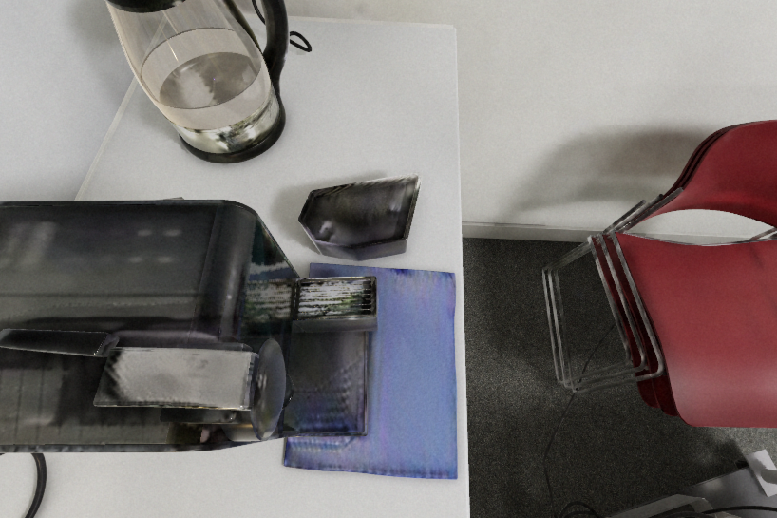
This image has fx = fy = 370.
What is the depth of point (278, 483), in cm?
40.9
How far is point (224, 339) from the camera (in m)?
0.242
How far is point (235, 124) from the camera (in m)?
0.527
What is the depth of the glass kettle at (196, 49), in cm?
47.2
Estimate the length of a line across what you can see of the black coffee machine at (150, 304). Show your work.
True span: about 17.6 cm
Opposite edges: (150, 199), (152, 452)
Span in pixels = sqrt((152 - 150)^2 + (452 - 199)^2) = 253 px
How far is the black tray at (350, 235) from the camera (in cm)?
49.1
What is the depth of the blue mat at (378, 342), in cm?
44.5
